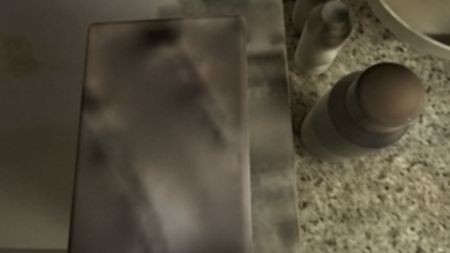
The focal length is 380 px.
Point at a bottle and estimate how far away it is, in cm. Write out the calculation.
Position in the image: (341, 143)
Edges: (322, 95), (372, 153)
Span in the image = √((372 − 322)² + (153 − 95)²) = 77 px
True span ≈ 7.0 cm
Depth = focal length × true span ÷ span in the image = 380 × 7.0 ÷ 77 = 34.5 cm
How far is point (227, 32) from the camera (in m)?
0.265
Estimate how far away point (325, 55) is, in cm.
45.6
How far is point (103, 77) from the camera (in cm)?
26.8
